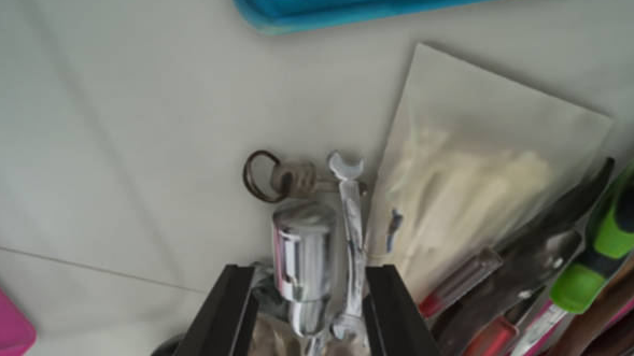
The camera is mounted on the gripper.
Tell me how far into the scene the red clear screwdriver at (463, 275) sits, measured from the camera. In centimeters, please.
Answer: 14.4
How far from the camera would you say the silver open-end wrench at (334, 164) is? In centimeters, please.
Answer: 13.6
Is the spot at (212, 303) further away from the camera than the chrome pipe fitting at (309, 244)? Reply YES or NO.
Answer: NO.
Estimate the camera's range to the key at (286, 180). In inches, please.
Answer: 5.5
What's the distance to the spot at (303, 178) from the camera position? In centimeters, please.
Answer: 13.8
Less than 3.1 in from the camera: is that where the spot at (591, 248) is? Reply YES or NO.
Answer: NO.
